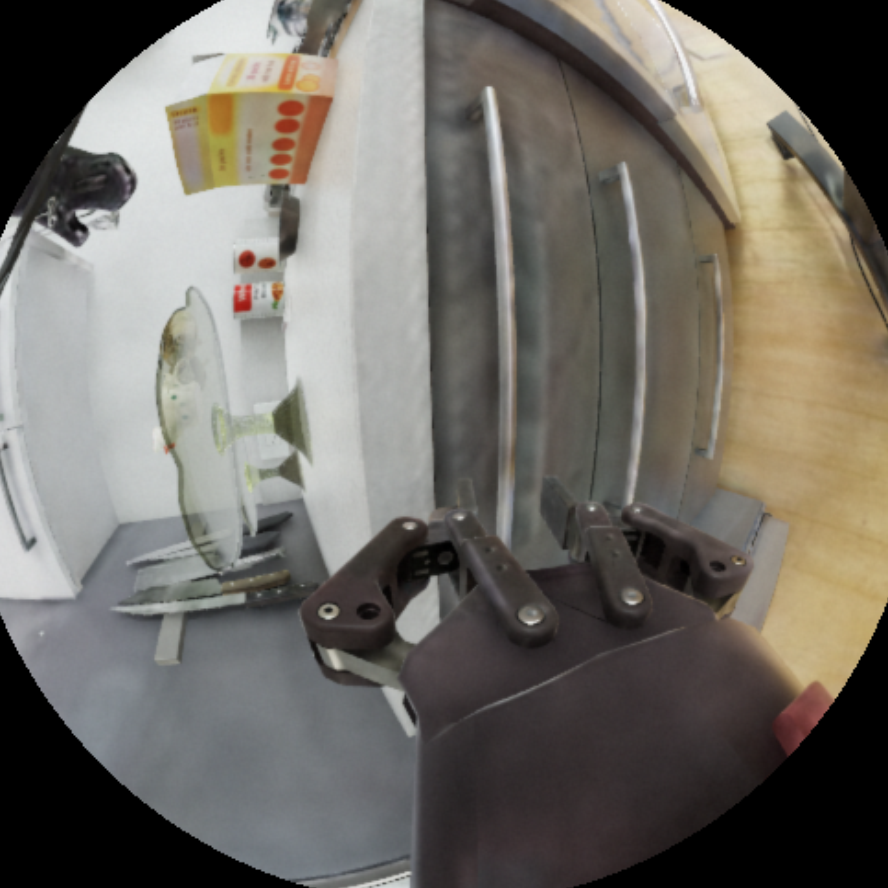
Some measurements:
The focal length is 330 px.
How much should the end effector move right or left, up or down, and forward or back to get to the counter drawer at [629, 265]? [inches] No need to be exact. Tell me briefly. 6in right, 7in up and 5in forward.
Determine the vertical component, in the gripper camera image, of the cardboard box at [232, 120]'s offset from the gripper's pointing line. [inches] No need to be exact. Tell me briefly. A correction of 11in up.
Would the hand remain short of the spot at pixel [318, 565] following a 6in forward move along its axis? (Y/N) Y
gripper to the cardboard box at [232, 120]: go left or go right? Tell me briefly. Looks like left.
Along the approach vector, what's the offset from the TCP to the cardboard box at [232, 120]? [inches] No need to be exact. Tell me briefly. Looks like 2in.
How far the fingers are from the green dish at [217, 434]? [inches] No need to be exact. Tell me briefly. 11in away.
